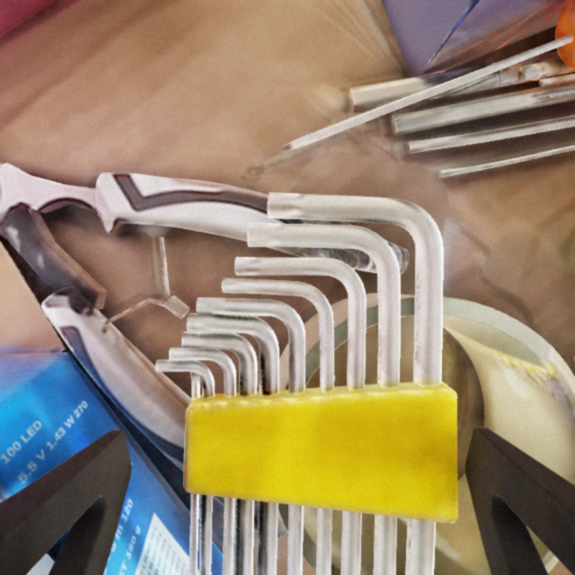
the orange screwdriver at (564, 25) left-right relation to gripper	Right
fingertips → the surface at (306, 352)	2.4 cm
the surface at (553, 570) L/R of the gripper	Right
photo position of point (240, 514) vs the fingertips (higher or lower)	Lower
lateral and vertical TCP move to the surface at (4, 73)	Left: 10.7 cm, then up: 8.4 cm
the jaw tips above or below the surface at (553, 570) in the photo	Above
